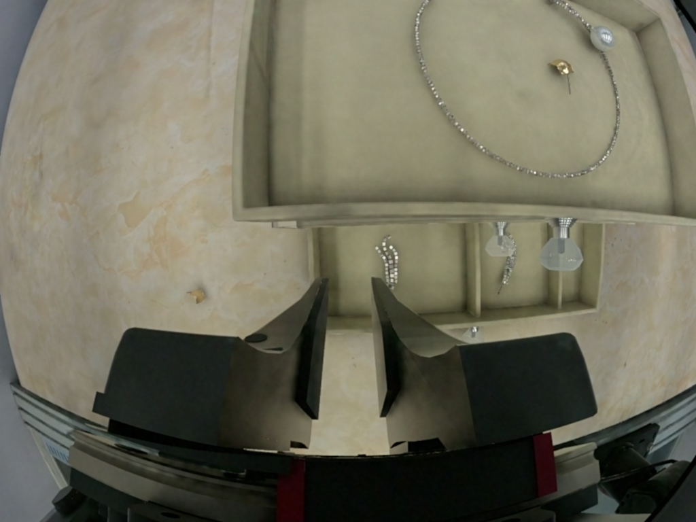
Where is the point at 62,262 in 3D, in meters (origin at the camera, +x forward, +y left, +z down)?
(0.224, 0.307, 0.002)

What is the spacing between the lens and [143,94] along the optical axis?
0.207 meters

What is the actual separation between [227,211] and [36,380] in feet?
1.342

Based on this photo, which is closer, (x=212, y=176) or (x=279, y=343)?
(x=279, y=343)

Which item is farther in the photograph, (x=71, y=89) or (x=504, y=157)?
(x=71, y=89)

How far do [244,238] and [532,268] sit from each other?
0.736ft

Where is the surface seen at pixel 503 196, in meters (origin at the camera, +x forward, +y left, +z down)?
(0.106, -0.060, -0.025)

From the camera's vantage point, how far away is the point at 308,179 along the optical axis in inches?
4.20

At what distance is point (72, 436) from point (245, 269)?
39.7 cm

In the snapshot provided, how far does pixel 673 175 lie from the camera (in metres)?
0.098

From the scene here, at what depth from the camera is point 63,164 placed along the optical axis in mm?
214

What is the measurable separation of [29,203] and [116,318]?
209mm

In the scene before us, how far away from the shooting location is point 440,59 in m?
0.101

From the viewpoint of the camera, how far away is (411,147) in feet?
0.344

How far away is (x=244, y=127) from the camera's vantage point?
0.081 metres

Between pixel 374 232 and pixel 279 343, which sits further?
pixel 374 232

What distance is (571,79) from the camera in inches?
3.89
